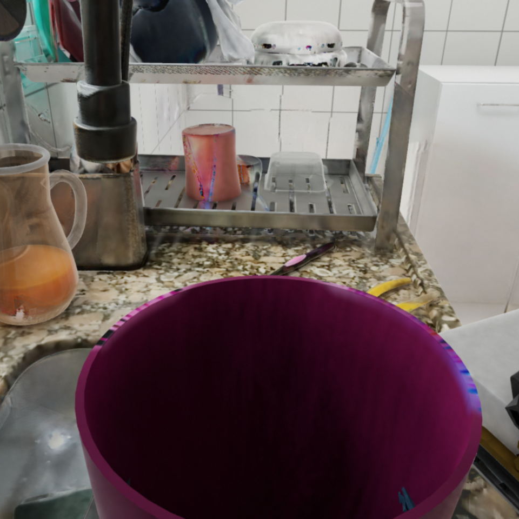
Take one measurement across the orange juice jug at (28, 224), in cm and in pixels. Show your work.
True size ~ 18.8 cm
Endpoints: (19, 143), (40, 322)
Size in the image = sqrt((40 - 19)**2 + (322 - 143)**2) = 180 px
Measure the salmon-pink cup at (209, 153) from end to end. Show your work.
True size ~ 12.8 cm
Endpoints: (208, 123), (213, 201)
Size in the image = sqrt((213 - 208)**2 + (201 - 123)**2) = 78 px
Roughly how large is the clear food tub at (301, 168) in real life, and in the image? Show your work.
True size ~ 9.1 cm
Endpoints: (267, 171), (323, 173)
Size in the image = sqrt((323 - 267)**2 + (173 - 171)**2) = 56 px
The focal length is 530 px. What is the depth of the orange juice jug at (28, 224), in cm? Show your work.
Distance from the camera = focal length * true size / size in the image = 530 * 18.8 / 180 = 55.4 cm
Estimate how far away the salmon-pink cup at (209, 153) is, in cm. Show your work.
Distance from the camera = focal length * true size / size in the image = 530 * 12.8 / 78 = 87.0 cm
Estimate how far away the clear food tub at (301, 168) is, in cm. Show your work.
Distance from the camera = focal length * true size / size in the image = 530 * 9.1 / 56 = 86.1 cm
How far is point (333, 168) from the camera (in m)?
0.943
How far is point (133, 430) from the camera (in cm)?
15.8
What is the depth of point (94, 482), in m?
0.109
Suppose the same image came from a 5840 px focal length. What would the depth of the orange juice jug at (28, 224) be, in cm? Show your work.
Distance from the camera = focal length * true size / size in the image = 5840 * 18.8 / 180 = 610.0 cm
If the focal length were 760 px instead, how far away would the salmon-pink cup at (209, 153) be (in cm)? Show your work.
Distance from the camera = focal length * true size / size in the image = 760 * 12.8 / 78 = 124.7 cm
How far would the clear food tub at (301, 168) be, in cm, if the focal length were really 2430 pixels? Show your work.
Distance from the camera = focal length * true size / size in the image = 2430 * 9.1 / 56 = 394.9 cm
